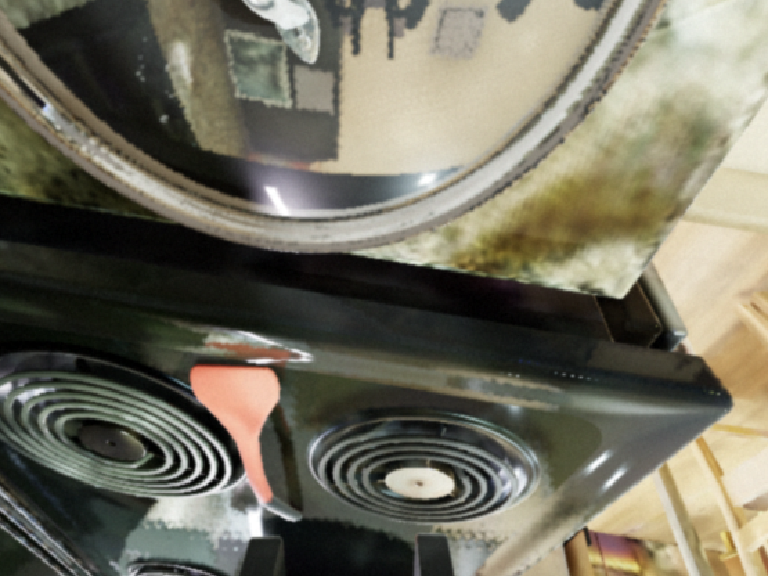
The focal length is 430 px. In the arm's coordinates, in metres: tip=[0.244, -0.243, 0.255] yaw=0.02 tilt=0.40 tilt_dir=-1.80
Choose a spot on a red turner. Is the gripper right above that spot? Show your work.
Red turner: pixel (229, 393)
Where the gripper would land: (394, 188)
Gap right in the image: about -0.093 m
Gap up in the image: about -0.109 m
Image right, in the arm's axes = (cos(yaw), sin(yaw)) = (cos(0.02), sin(0.02)) = (1.000, 0.020)
Image up, in the arm's axes = (-sin(yaw), cos(yaw)) = (-0.020, 1.000)
Move = gap right * image right + gap up * image up = -0.093 * (1.000, 0.020) + (-0.109) * (-0.020, 1.000) = (-0.091, -0.111) m
Target = tip + move = (0.244, -0.243) + (-0.091, -0.111) = (0.153, -0.354) m
Length of the move = sqrt((-0.091)^2 + (-0.111)^2) = 0.144 m
Lined up (within 0.02 m)? 0.144 >= 0.02, so no
